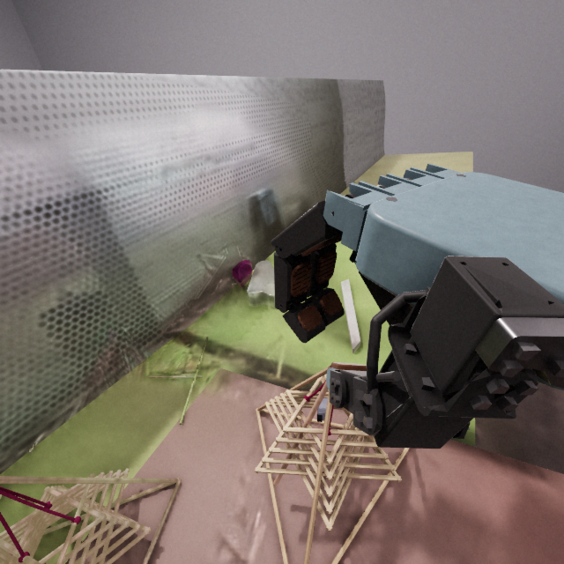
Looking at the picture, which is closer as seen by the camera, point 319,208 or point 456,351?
point 456,351

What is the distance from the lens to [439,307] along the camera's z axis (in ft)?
0.25

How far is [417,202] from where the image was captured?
122 mm

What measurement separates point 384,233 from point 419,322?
39 mm

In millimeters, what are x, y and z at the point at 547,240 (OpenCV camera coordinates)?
(94, -15, 99)

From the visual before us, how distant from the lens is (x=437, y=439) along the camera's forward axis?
97mm

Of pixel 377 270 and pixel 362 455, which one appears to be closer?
pixel 377 270

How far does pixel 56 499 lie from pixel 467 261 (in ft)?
1.20

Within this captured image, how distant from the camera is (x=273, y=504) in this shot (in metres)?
0.29

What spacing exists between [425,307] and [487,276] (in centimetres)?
2.0

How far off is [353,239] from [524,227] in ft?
0.21

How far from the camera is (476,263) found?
7.3 centimetres

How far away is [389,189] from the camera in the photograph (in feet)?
0.46

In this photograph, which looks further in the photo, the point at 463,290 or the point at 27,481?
the point at 27,481

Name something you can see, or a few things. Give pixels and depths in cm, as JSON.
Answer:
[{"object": "wooden stick pyramid", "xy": [286, 399], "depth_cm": 28.1}, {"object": "whitish flat bar", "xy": [357, 340], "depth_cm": 47.2}]

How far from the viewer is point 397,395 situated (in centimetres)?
9.0

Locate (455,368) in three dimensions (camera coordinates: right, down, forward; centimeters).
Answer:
(4.3, 2.2, 7.0)

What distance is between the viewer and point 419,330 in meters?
0.09
